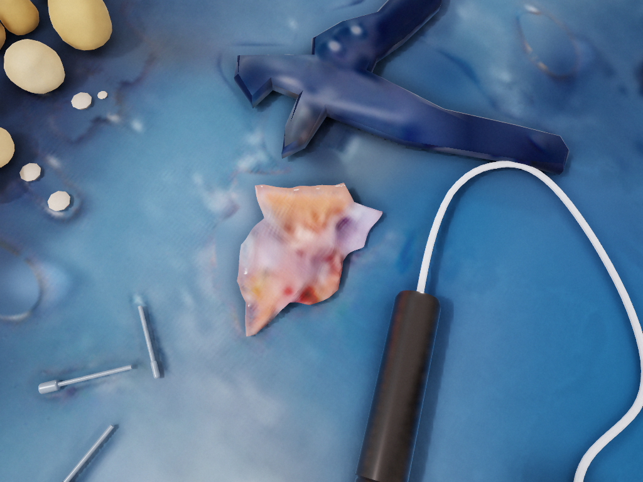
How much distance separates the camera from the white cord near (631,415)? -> roughly 257 mm
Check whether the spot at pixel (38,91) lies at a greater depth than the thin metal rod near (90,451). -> yes
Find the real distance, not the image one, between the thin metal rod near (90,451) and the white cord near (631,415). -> roughly 259 mm
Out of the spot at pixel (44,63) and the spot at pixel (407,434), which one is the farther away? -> the spot at pixel (44,63)
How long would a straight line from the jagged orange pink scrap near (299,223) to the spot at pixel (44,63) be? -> roughly 176 mm
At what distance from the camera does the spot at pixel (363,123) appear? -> roughly 308 mm
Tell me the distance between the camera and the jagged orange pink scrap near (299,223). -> roughly 282 mm
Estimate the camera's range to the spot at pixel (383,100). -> roughly 311 mm
